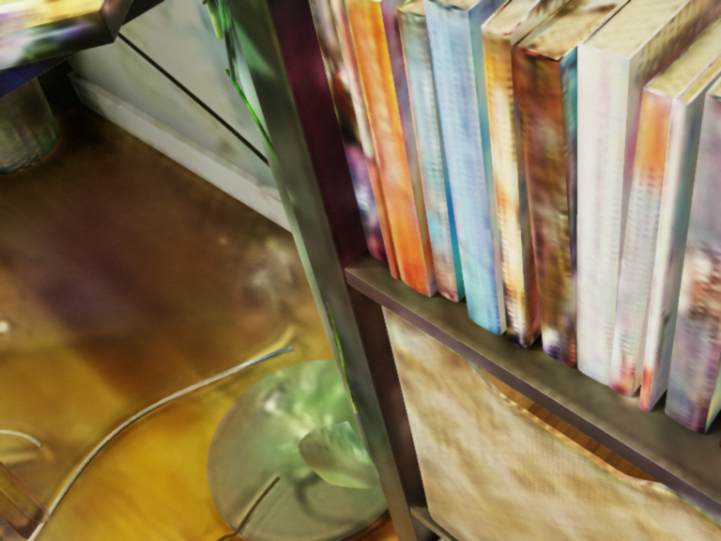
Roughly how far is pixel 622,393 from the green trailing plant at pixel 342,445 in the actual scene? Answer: 0.313 m
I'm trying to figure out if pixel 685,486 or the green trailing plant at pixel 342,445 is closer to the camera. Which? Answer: pixel 685,486
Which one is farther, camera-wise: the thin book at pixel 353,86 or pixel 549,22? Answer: the thin book at pixel 353,86
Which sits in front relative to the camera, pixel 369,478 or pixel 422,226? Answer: pixel 422,226
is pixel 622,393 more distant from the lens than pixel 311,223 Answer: no
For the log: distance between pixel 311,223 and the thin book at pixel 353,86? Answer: 0.132 m
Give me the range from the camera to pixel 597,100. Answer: 0.335 m
